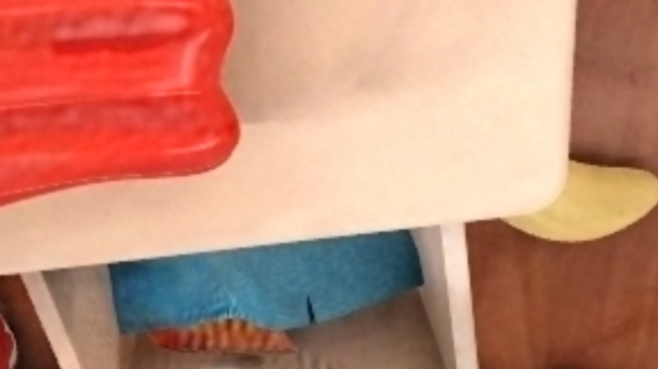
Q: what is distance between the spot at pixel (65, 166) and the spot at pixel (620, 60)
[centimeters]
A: 21.2 centimeters.
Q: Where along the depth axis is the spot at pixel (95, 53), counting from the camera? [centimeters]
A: 9.7 centimeters.
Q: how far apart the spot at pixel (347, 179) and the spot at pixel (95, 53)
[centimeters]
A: 7.1 centimeters.
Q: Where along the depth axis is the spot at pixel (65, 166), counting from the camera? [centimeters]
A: 10.2 centimeters.
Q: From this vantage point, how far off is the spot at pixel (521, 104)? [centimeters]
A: 15.2 centimeters.
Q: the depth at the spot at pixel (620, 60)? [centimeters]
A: 26.3 centimeters.
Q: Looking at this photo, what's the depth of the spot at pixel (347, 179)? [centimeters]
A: 15.6 centimeters.
